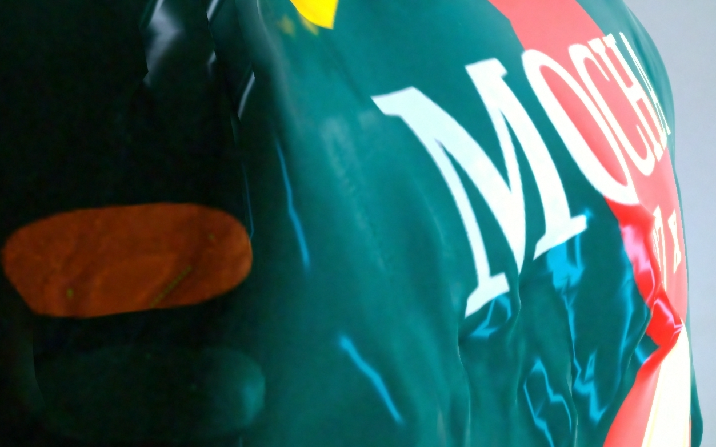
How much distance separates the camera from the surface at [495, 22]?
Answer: approximately 0.111 m
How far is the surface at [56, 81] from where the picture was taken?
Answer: approximately 0.049 m
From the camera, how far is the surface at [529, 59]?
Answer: approximately 0.112 m
